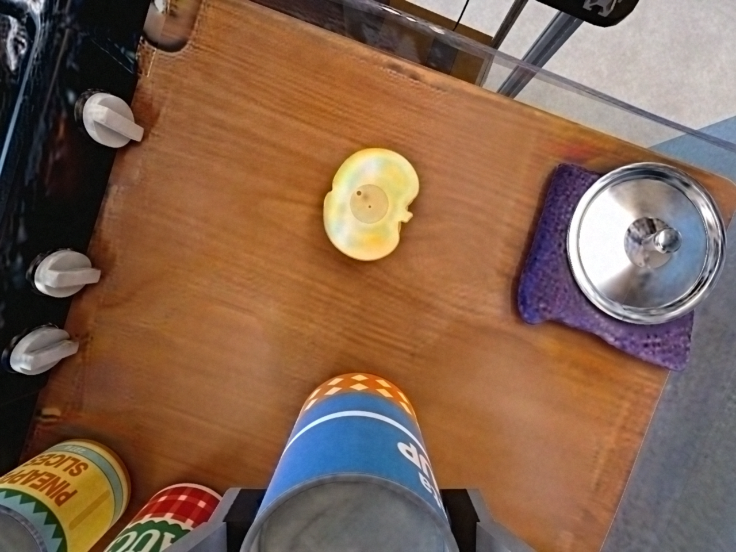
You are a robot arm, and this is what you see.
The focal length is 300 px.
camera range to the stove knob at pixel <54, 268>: 17 centimeters
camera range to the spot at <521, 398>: 20 centimeters
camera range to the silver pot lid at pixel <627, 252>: 18 centimeters
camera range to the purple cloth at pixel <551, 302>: 19 centimeters
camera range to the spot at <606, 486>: 21 centimeters
